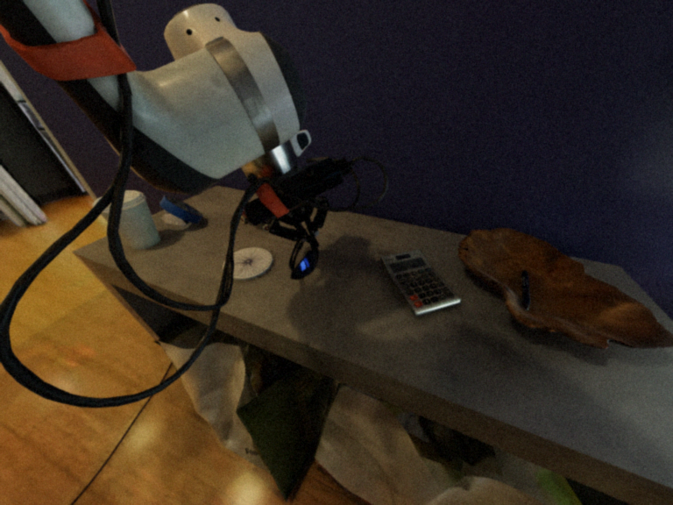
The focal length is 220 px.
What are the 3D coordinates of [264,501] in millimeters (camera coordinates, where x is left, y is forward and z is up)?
(236, 712, -812)

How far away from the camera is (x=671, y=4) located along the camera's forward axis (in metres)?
0.322

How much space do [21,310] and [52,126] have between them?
109.4 centimetres

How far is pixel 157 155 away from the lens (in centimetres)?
17.6

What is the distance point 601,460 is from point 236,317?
508mm

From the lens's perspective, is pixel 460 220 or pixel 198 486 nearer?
pixel 460 220

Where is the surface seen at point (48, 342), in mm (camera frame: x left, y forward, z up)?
(1465, 1109, -457)

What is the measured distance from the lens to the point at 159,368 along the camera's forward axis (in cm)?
102.3

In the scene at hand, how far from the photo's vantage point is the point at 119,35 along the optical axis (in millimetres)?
618

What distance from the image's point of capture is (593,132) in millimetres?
425

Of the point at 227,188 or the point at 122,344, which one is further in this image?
the point at 122,344

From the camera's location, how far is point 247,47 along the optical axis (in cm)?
18.2

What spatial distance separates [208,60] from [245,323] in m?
0.349

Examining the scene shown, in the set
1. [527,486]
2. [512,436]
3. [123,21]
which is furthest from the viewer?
[123,21]

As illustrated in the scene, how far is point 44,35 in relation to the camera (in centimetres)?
11.1

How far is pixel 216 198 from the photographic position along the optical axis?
2.435 feet

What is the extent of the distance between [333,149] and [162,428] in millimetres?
1207

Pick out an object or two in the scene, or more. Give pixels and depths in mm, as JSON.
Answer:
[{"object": "black sunglasses", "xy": [306, 265], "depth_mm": 421}, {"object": "blue tape roll", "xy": [169, 202], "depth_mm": 539}, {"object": "brown wooden dish", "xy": [555, 273], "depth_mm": 445}, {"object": "grey calculator", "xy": [407, 278], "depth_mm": 438}, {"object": "white round disc", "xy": [250, 265], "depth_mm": 473}, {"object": "pale blue paper cup", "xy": [136, 216], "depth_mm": 474}]
